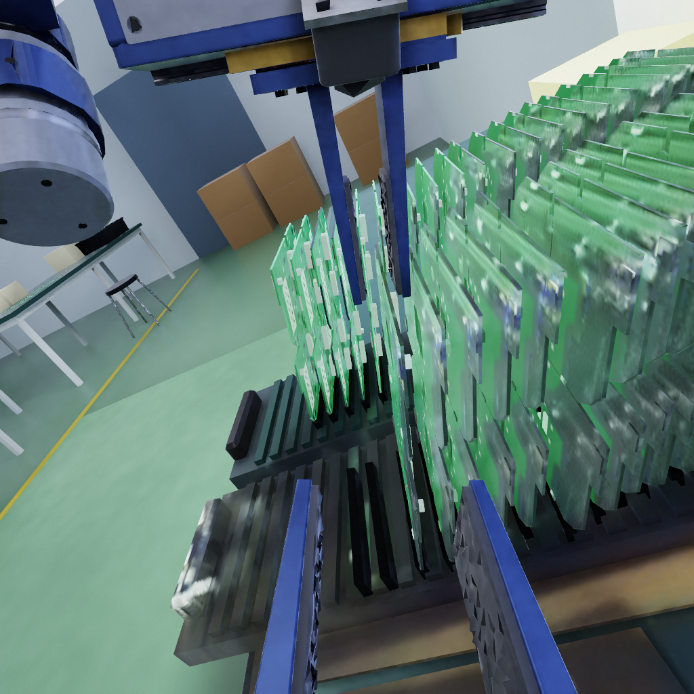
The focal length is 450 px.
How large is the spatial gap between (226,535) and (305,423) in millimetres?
118

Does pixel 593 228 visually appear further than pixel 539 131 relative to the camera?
No

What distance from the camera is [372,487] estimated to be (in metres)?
0.316

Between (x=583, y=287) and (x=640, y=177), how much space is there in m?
0.047

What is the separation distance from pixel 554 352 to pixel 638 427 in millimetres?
51

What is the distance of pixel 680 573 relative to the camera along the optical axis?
223 millimetres

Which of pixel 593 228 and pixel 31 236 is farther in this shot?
pixel 31 236

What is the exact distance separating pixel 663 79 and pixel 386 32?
0.229m

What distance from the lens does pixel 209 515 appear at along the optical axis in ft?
1.185

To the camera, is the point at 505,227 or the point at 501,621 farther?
the point at 505,227

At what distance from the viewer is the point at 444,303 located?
0.208m

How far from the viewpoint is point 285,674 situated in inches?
3.07

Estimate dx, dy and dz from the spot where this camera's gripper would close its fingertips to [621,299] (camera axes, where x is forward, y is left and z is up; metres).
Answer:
(0.022, -0.078, 0.063)

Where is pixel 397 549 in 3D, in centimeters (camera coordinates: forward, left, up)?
(27.6, -3.1, -12.4)

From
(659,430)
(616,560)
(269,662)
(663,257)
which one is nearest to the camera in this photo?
(269,662)

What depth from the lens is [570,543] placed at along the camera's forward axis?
23.9cm

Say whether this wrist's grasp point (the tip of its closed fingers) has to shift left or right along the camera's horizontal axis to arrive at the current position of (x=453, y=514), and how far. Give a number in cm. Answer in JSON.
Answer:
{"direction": "right", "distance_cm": 3.5}

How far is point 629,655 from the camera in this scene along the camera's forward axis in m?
0.207

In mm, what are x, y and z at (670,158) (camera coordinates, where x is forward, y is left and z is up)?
(196, -140, 82)

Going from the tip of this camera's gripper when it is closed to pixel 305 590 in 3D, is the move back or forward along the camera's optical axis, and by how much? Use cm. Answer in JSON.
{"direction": "back", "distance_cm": 3.3}

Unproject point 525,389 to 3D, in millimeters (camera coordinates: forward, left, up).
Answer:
(204, -80, -19)

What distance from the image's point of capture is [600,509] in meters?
0.235

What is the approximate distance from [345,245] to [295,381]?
34.2cm

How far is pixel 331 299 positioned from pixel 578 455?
0.231 metres

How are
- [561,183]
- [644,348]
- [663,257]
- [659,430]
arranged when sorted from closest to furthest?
[663,257] < [644,348] < [659,430] < [561,183]

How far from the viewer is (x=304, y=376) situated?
380 millimetres

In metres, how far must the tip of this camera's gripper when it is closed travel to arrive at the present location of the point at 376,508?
0.184
